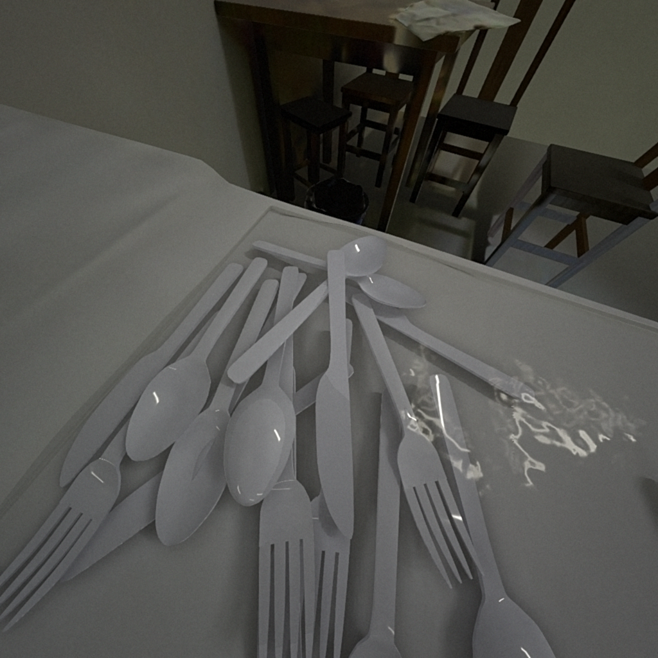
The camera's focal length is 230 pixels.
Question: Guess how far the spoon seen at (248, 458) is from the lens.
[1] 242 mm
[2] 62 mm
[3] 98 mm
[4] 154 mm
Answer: 3

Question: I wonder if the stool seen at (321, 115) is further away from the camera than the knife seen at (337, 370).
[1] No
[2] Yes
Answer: 2

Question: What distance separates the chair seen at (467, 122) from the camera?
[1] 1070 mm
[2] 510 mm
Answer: 1

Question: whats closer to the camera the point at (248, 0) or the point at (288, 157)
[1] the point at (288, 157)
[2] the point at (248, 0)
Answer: 2

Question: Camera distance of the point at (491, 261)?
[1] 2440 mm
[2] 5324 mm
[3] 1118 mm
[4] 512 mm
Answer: 3

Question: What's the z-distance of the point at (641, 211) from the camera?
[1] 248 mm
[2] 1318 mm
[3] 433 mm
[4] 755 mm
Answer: 4

